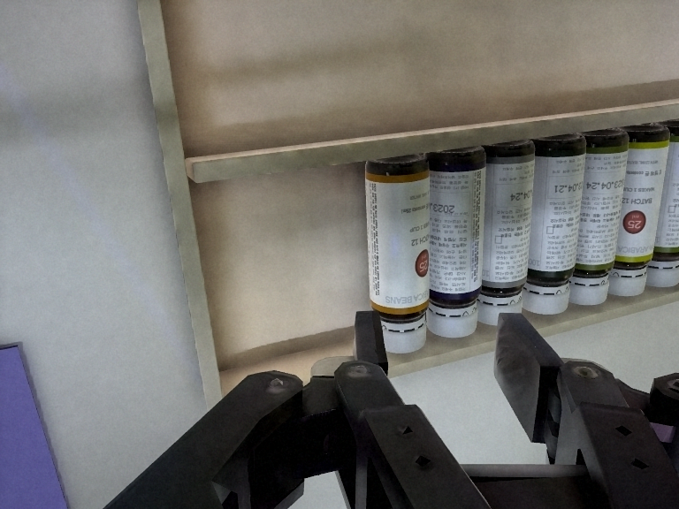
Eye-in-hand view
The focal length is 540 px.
Straight-line distance, the surface at (162, 34) to the white bottle seen at (397, 273)? Round it. Best guess: 11 cm.
Depth to the surface at (116, 368), please. Round it. I'd estimate 21 cm.
Say which is nearer to the lens: the surface at (162, 34) or the white bottle seen at (397, 273). The surface at (162, 34) is closer to the camera.
Measure the surface at (197, 204) to the surface at (266, 413), straight line. Round it. Roughly 11 cm.
Find out if the surface at (296, 436) is farther than 20 cm from the camera
(yes/no) No.
